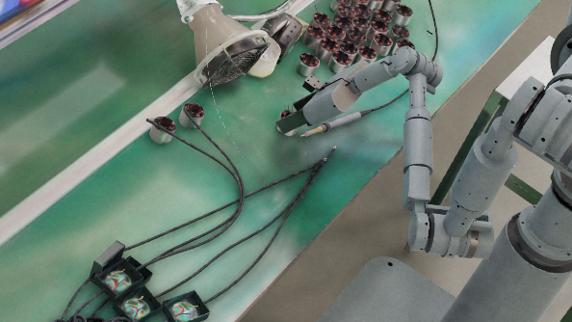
So how far away from us is the controller housing at pixel (129, 308) in this picture?
A. 2.11 m
B. 1.00 m
C. 0.47 m
A
What distance separates the point at (486, 312) from the camera?
A. 1.18 m
B. 2.51 m
B
What distance separates the point at (300, 163) from the camera?
A. 1.18 m
B. 2.49 m
B
depth of the point at (496, 286)
A. 2.47 m
B. 8.19 m
C. 4.50 m
D. 14.91 m
A
What's the camera depth reading for the point at (143, 3)?
A. 11.82 m
B. 1.29 m
C. 5.64 m
D. 2.69 m
D
How far into the scene is the point at (291, 245), counting from the camera?
A. 5.54 m
B. 3.59 m
C. 2.33 m
C
Report the depth value at the point at (213, 82).
A. 2.52 m
B. 0.54 m
C. 1.17 m
D. 0.25 m
A
